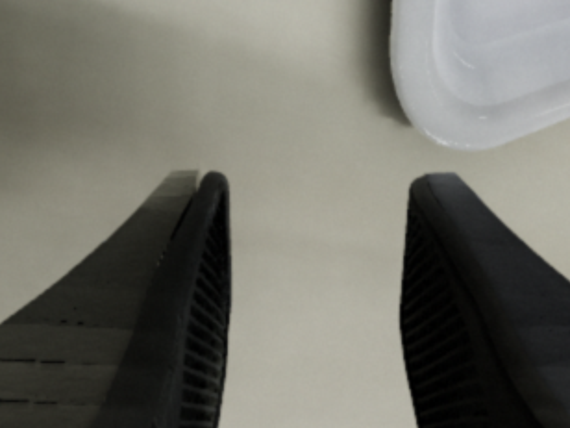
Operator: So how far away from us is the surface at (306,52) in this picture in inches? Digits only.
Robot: 6.5
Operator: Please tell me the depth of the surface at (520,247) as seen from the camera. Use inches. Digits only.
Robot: 3.7
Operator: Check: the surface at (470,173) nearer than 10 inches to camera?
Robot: Yes
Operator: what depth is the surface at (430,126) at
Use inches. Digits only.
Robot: 6.9
